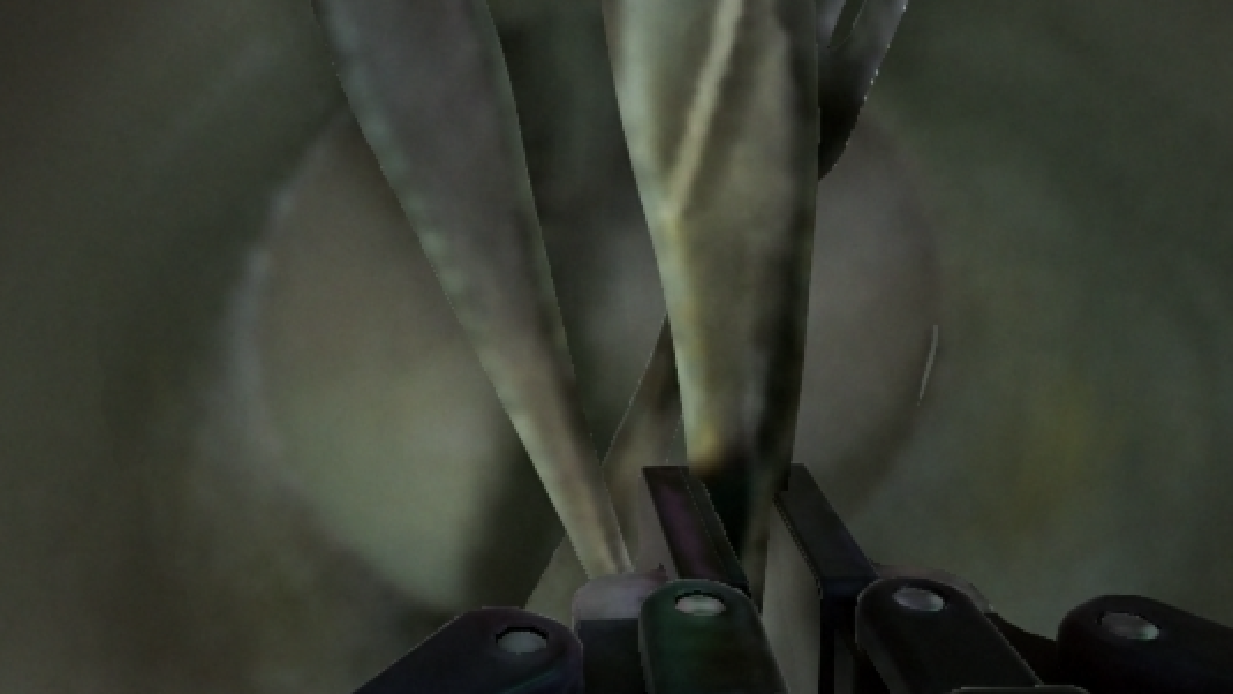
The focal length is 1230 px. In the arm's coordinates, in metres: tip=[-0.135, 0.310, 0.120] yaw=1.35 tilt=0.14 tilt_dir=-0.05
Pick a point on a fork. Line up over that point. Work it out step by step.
Fork: pixel (870, 42)
Where the gripper would land: (647, 336)
Gap right in the picture ≈ 0.021 m
Gap up in the picture ≈ 0.061 m
Picture right, in the arm's axes = (cos(yaw), sin(yaw)) = (cos(1.35), sin(1.35)) = (0.219, 0.976)
Picture up, in the arm's axes = (-sin(yaw), cos(yaw)) = (-0.976, 0.219)
Move = gap right × picture right + gap up × picture up = 0.021 × (0.219, 0.976) + 0.061 × (-0.976, 0.219) = (-0.055, 0.034) m
Target = tip + move = (-0.135, 0.310) + (-0.055, 0.034) = (-0.190, 0.344) m
Distance to move = √((-0.055)² + 0.034²) = 0.065 m
Already lined up (within 0.02 m)? 0.065 ≥ 0.02, so no
